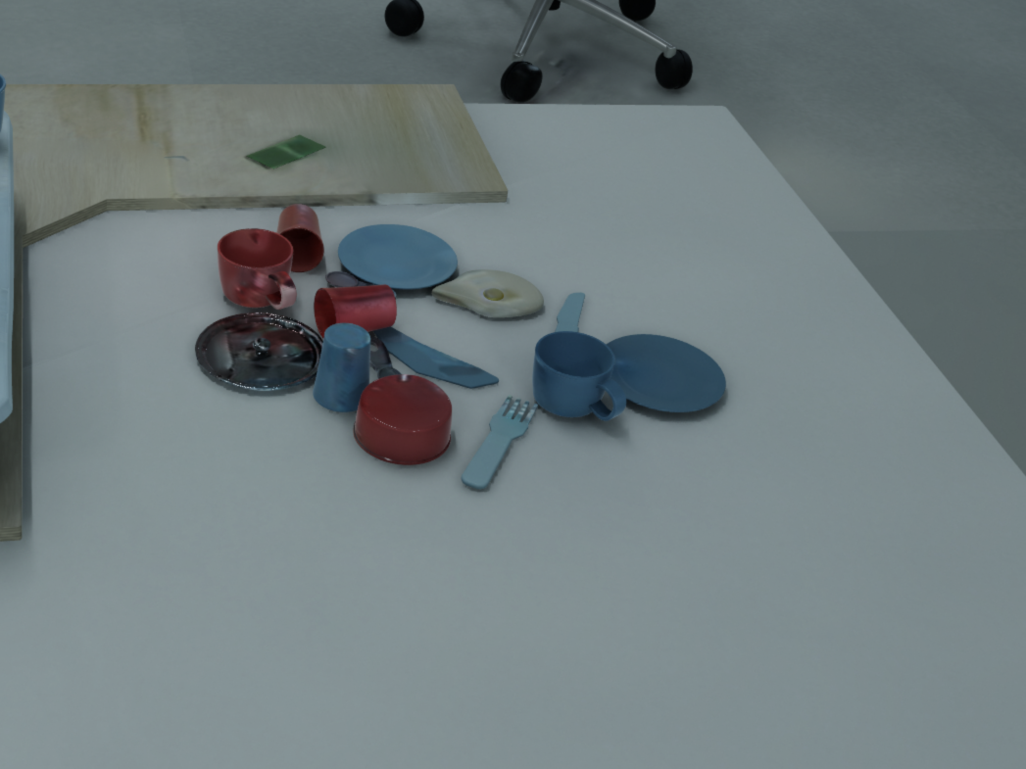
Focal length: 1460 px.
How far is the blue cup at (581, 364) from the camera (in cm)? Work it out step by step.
Physical size: about 6.5 cm
Opposite edges: (576, 417), (584, 334)
Size in the image = sqrt((584 - 576)^2 + (417 - 334)^2) = 83 px
Depth = focal length * physical size / size in the image = 1460 * 6.5 / 83 = 114.3 cm
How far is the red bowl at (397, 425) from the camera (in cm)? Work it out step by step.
Physical size: about 6.6 cm
Opposite edges: (355, 416), (451, 422)
Size in the image = sqrt((451 - 355)^2 + (422 - 416)^2) = 96 px
Depth = focal length * physical size / size in the image = 1460 * 6.6 / 96 = 100.4 cm
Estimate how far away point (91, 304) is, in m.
1.121
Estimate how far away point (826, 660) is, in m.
0.903
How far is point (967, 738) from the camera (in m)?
0.865
